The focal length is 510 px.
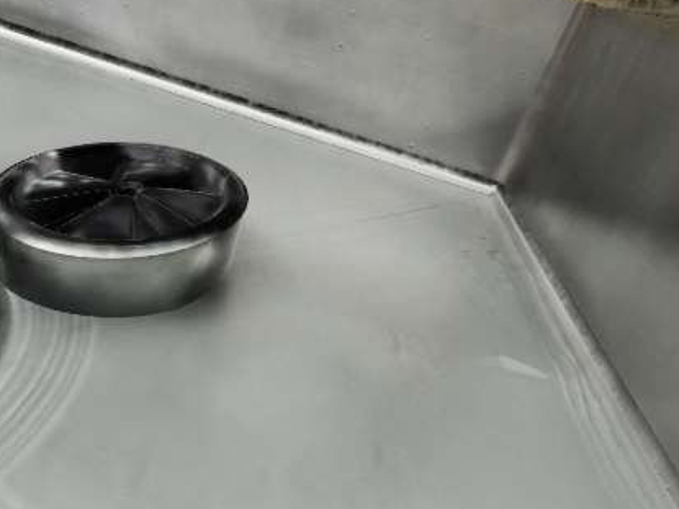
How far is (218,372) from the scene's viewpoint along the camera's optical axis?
0.163 m

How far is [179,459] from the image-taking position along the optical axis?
135 mm

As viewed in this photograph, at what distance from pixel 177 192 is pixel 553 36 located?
0.893 feet

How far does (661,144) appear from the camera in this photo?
21.2cm

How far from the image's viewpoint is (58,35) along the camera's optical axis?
0.352 meters

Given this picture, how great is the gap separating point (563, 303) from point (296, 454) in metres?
0.164

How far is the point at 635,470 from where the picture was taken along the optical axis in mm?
171

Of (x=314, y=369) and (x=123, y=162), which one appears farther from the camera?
(x=123, y=162)

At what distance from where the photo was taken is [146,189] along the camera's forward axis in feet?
0.632

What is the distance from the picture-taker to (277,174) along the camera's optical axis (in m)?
0.302

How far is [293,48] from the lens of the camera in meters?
0.346

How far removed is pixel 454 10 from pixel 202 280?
253 mm

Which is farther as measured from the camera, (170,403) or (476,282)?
(476,282)

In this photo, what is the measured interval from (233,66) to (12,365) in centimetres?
26.4

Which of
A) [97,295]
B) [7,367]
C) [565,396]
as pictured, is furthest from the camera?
[565,396]

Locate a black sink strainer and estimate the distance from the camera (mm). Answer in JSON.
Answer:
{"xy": [48, 215], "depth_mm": 186}

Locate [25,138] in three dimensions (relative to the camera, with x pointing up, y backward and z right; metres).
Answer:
(0.056, -0.252, -0.152)

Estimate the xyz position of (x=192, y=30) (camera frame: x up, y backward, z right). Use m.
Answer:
(0.151, -0.345, -0.099)
